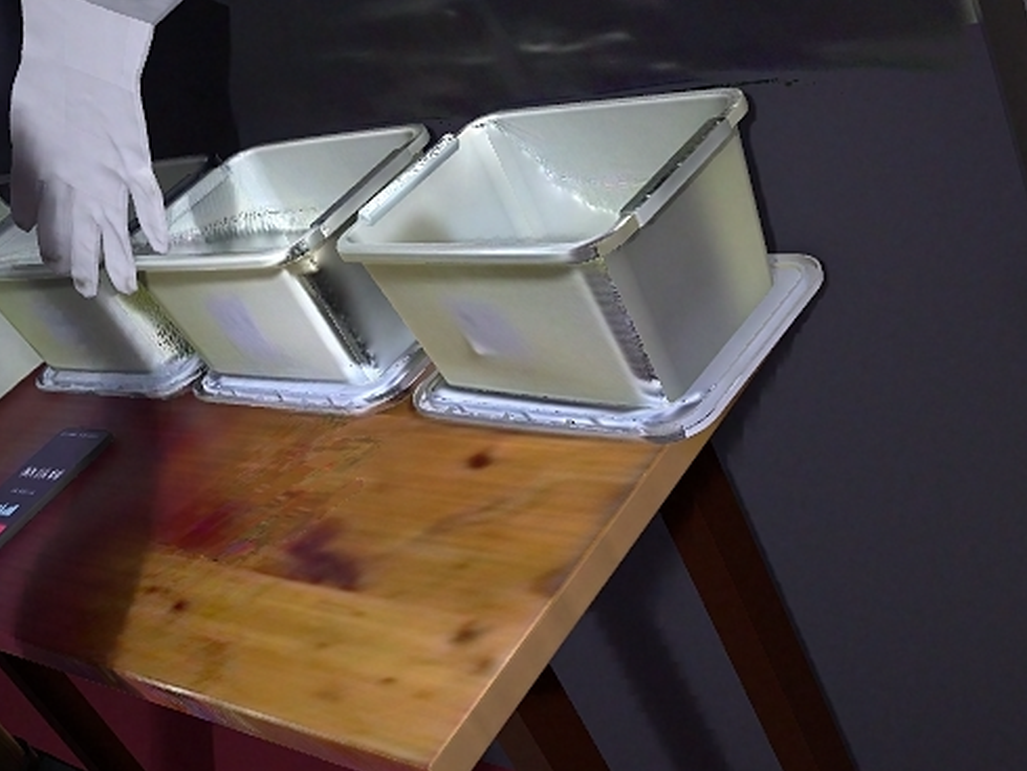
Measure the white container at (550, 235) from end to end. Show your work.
Real size ≈ 24.2 cm
Edges: (373, 279), (764, 240)
Size in pixels = √((764 - 373)² + (279 - 240)²) = 393 px
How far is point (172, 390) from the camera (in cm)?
112.1
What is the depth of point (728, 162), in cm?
80.1
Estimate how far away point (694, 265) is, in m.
0.791
